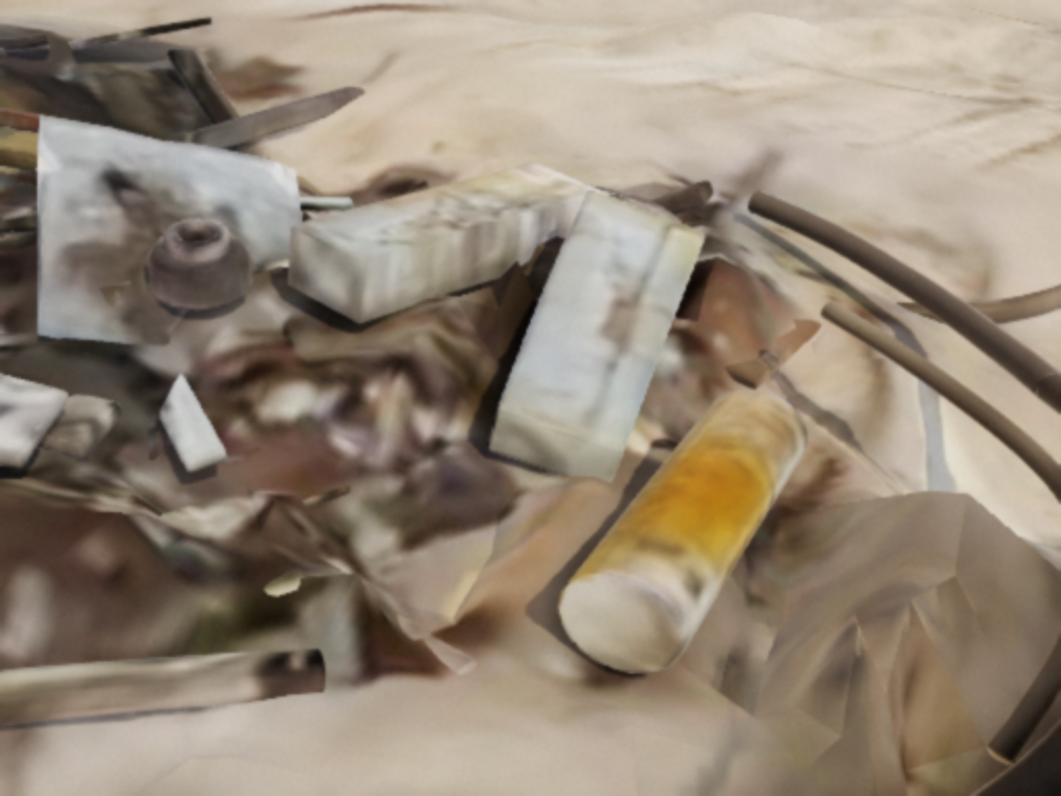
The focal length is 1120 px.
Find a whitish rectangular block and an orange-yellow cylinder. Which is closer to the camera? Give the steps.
Whitish rectangular block: pixel (593, 332), depth ≈ 15.3 cm
Orange-yellow cylinder: pixel (680, 533), depth ≈ 12.1 cm
Comparison: 12.1 < 15.3
Closer: orange-yellow cylinder
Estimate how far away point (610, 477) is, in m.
0.147
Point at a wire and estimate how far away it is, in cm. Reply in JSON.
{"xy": [1033, 376], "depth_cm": 15.3}
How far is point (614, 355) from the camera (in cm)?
15.1
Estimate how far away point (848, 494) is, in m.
0.153
